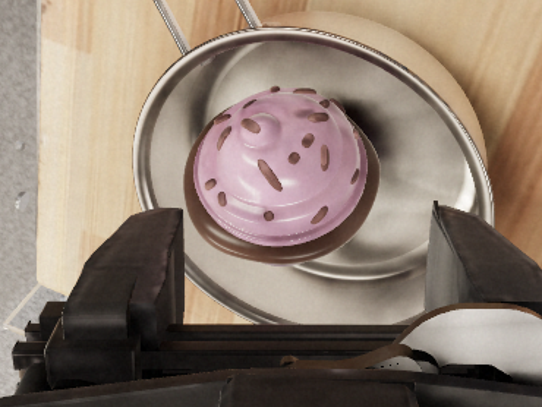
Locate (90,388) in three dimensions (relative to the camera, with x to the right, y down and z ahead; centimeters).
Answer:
(-2.7, 2.7, 12.1)

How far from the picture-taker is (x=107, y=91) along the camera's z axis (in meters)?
0.26

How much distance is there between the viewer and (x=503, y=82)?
21.2 cm

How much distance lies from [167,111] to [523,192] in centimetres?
10.1

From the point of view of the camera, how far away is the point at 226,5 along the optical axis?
0.742 ft

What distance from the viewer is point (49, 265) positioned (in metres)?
0.31

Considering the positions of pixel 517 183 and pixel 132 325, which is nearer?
pixel 132 325

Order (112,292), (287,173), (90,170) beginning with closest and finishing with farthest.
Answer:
(112,292) → (287,173) → (90,170)

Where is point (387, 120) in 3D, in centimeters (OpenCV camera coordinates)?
(3.2, -2.3, 22.7)

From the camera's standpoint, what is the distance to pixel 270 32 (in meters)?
0.19

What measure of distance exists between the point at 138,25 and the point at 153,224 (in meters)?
0.09

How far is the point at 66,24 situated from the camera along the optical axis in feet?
0.81

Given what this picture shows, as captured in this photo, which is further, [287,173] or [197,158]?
[197,158]

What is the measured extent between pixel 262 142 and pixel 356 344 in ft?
0.22

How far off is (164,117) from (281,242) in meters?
0.05

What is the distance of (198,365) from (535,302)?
2.20 inches

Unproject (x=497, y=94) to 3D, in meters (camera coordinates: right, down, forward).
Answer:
(0.059, -0.029, 0.214)

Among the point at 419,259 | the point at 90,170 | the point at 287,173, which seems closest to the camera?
the point at 287,173

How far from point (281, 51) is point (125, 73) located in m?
0.05

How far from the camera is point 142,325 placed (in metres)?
0.14

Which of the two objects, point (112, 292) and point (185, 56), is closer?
point (112, 292)

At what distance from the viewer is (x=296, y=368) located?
12.5 cm

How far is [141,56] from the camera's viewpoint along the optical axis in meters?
0.24
